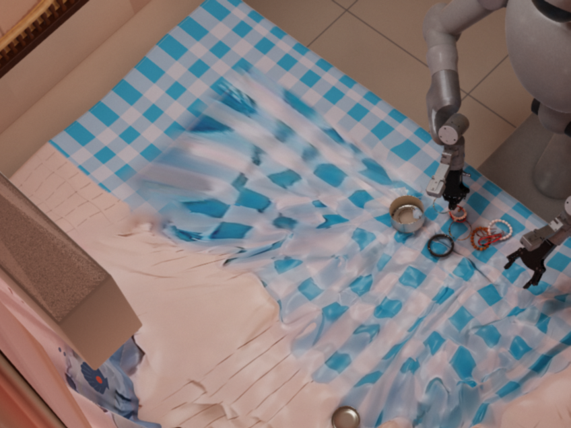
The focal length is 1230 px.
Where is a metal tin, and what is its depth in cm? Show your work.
Pixel: (399, 202)
Opposite edges: (407, 195), (407, 232)
Span in the image = 232 - 195 = 37 px
Real span ≈ 11.3 cm
Distance = focal length * real span / span in the image = 1230 * 11.3 / 37 = 375.6 cm
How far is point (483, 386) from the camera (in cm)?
331.7
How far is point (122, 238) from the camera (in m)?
3.748
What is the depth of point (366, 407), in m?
3.416
